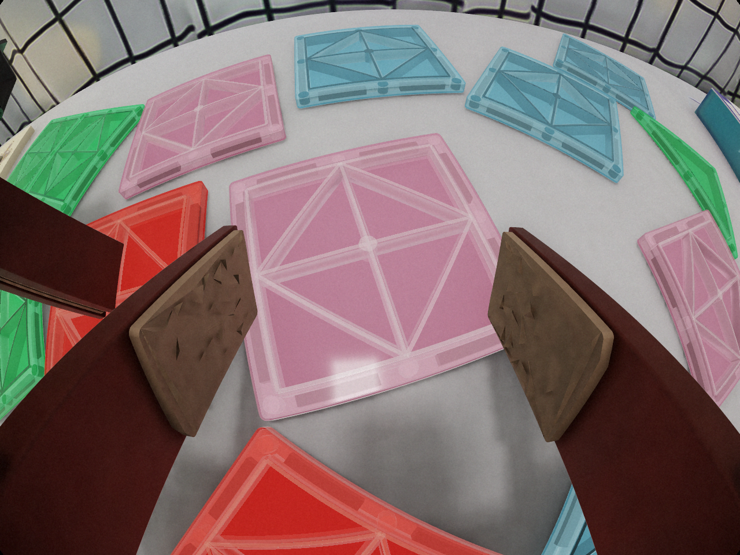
Question: Which side of the fingers is the blue square tile seen at 356,69 on, and how far over?
Answer: Left 0.3 inches.

Question: Shift needed to aim at the green square seen at 60,185, excluding any forward motion?
[A] left 6.5 inches, down 1.1 inches
[B] left 6.5 inches, up 1.1 inches
[C] right 6.5 inches, down 1.1 inches
[D] right 6.5 inches, up 1.1 inches
Answer: [B]

Question: what's the in-plane offset to the green triangle tile seen at 710,191 from the tool tip's line
[A] left 7.4 inches, down 1.2 inches
[B] right 7.4 inches, up 1.2 inches
[C] left 7.4 inches, up 1.2 inches
[D] right 7.4 inches, down 1.2 inches
Answer: [B]

Question: distance camera the green square seen at 60,185
[A] 0.9 inches
[B] 2.0 inches
[C] 4.1 inches
Answer: [C]

Question: Alignment to the pink square tile seen at 213,133, two components please: lateral and vertical.
[A] right 2.5 inches, down 1.3 inches
[B] right 2.5 inches, up 1.3 inches
[C] left 2.5 inches, up 1.3 inches
[D] left 2.5 inches, down 1.3 inches
Answer: [C]

Question: Gripper tips nearest to the spot at 541,115 or the spot at 566,54?
[A] the spot at 566,54
[B] the spot at 541,115
Answer: [B]

Question: Robot, how far are your fingertips from the spot at 607,69?
[A] 18.0 inches
[B] 74.0 inches
[C] 8.9 inches
[D] 36.5 inches
Answer: [C]

